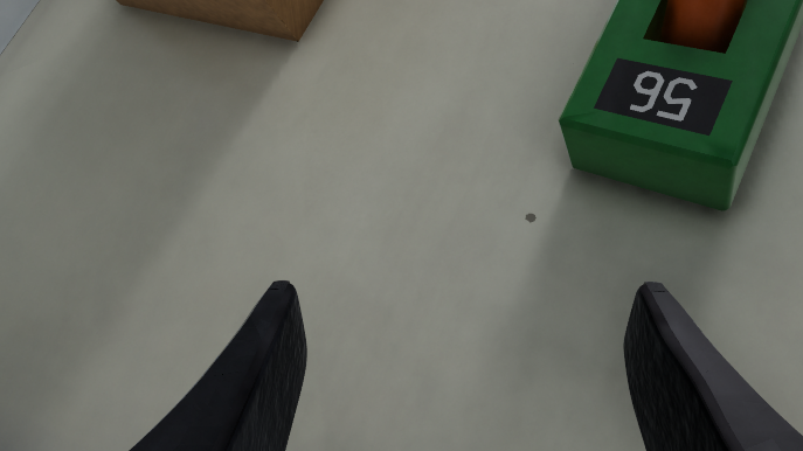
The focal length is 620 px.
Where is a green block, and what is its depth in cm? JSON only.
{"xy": [652, 108], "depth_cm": 19.0}
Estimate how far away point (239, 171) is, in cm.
27.9
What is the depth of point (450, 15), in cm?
27.7
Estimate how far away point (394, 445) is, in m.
0.21
